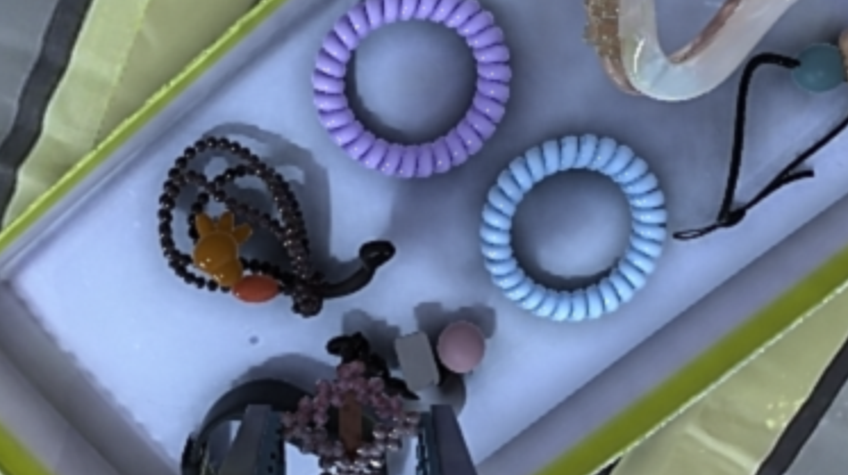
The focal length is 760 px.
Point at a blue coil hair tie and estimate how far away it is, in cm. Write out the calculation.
Location: (642, 232)
Edges: (482, 239), (666, 216)
Apparent size = √((666 - 482)² + (239 - 216)²) = 185 px
True size ≈ 5.4 cm
Depth = focal length · true size / apparent size = 760 · 5.4 / 185 = 22.2 cm
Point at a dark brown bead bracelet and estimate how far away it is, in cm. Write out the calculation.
Location: (303, 285)
Edges: (166, 181), (341, 297)
Apparent size = √((341 - 166)² + (297 - 181)²) = 210 px
True size ≈ 6.1 cm
Depth = focal length · true size / apparent size = 760 · 6.1 / 210 = 22.1 cm
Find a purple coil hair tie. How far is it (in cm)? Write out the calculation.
Location: (396, 160)
Edges: (311, 80), (509, 80)
Apparent size = 509 - 311 = 198 px
True size ≈ 5.5 cm
Depth = focal length · true size / apparent size = 760 · 5.5 / 198 = 21.1 cm
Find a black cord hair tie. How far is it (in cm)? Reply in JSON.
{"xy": [817, 69], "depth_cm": 20.8}
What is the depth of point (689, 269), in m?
0.23
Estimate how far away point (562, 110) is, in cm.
22.3
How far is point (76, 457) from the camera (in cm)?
23.7
